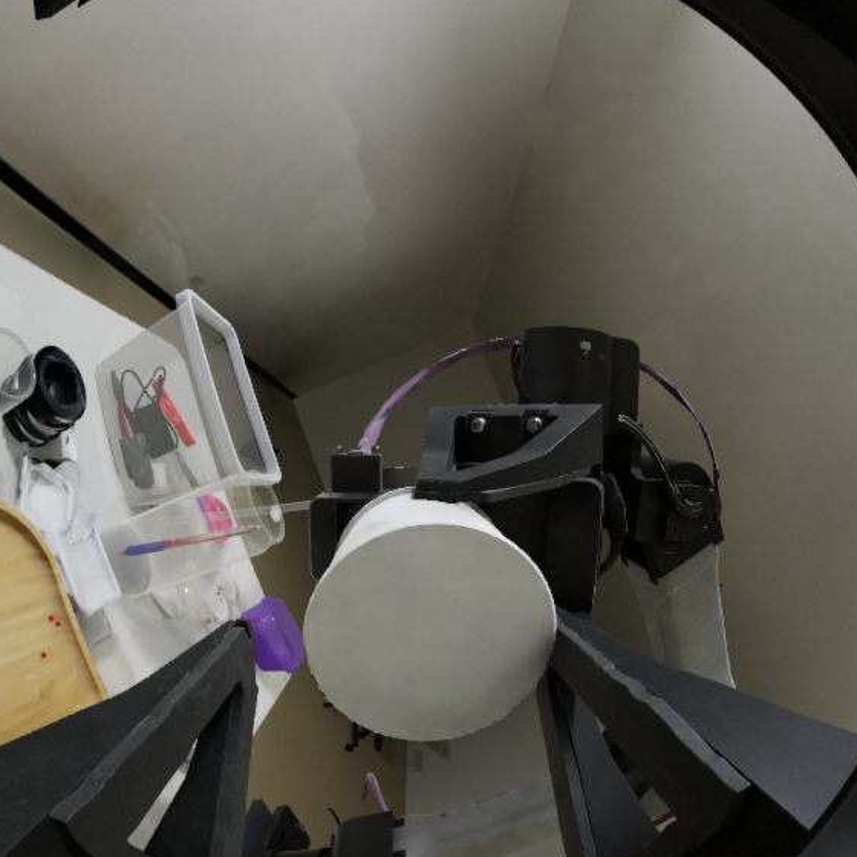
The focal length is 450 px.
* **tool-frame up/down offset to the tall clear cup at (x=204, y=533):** Down: 125 mm
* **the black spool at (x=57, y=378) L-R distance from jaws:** Left: 298 mm
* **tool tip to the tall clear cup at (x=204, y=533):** 304 mm
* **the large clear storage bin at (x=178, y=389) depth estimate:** 443 mm
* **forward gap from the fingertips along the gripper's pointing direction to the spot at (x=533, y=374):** 169 mm
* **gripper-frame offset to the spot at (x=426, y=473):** Right: 9 mm, up: 26 mm and forward: 31 mm
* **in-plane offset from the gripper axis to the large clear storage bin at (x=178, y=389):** Left: 217 mm and down: 35 mm
